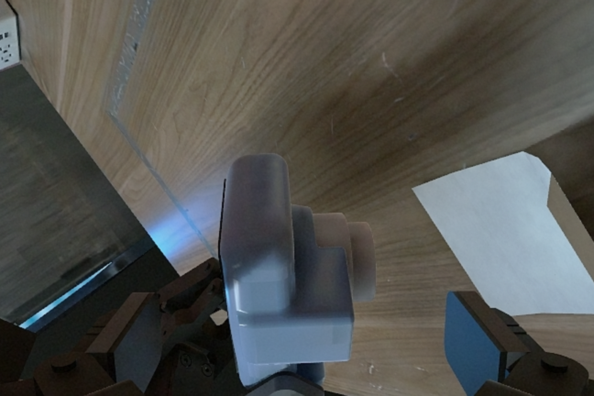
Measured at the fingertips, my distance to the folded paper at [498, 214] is 17.2 cm.
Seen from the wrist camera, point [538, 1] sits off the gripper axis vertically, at 10.3 cm up.
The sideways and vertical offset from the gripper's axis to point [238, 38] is 4.2 cm left and 10.5 cm up.
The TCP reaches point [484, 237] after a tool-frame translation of 11.1 cm right, 1.8 cm down and 14.2 cm forward.
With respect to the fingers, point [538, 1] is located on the right.
